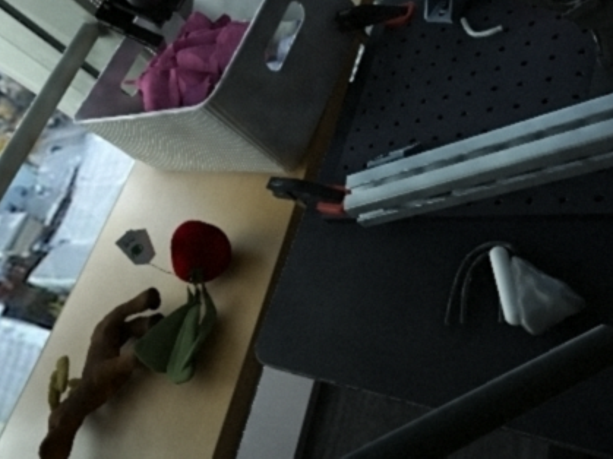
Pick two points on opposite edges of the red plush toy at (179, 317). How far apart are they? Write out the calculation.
Physical span ≈ 17.6 cm
Edge pixels: (160, 372), (212, 225)
Span in the image = sqrt((212 - 160)^2 + (372 - 225)^2) = 156 px
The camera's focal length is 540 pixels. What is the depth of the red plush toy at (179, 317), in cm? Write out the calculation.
Distance from the camera = focal length * physical span / span in the image = 540 * 17.6 / 156 = 60.9 cm
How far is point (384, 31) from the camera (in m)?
0.685
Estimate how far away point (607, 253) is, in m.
0.394
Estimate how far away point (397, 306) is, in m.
0.480
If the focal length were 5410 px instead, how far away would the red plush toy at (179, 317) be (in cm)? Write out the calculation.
Distance from the camera = focal length * physical span / span in the image = 5410 * 17.6 / 156 = 610.4 cm
